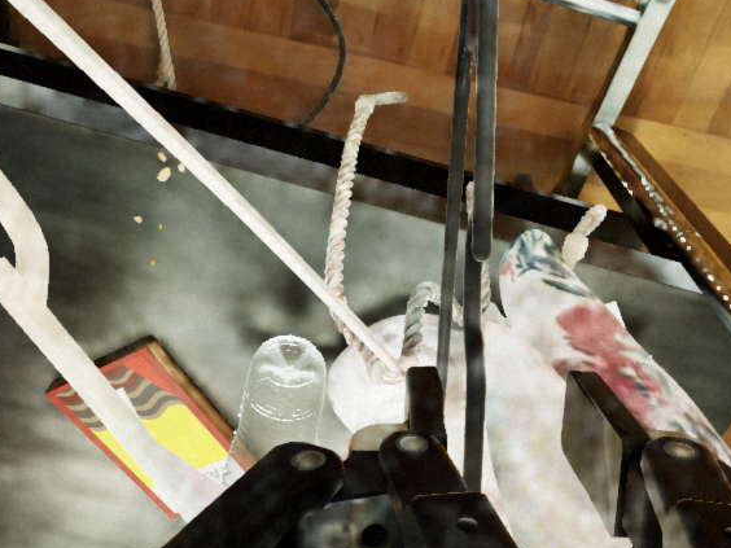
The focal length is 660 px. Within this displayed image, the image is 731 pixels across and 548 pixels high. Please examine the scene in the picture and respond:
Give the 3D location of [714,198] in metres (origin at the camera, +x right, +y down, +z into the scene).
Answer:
(0.510, -0.110, 0.969)

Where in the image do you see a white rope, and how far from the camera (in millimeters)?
(348,163), 492 millimeters

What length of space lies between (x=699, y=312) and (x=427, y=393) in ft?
1.504

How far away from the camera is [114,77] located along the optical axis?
20.3 cm

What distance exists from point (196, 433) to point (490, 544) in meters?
0.534

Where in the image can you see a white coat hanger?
(29, 290)

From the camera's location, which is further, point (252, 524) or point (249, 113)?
point (249, 113)

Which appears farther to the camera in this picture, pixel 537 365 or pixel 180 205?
pixel 180 205

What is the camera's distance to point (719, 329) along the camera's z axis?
538 millimetres

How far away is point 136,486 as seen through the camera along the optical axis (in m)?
0.649

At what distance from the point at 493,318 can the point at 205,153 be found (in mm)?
238

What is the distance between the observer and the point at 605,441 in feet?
0.450

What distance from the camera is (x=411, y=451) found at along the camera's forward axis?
0.117 meters

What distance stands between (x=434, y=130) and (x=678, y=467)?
843 mm

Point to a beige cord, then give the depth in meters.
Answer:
(158, 7), 0.834 meters

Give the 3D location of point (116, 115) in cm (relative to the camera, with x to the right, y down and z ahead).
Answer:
(-18.4, -11.7, 48.8)

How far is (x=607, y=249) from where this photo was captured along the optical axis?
1.777ft

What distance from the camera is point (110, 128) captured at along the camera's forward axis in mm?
467

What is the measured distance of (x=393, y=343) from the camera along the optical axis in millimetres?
508

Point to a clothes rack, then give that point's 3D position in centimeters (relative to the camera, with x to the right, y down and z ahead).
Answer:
(699, 264), at (25.8, -0.7, 51.4)
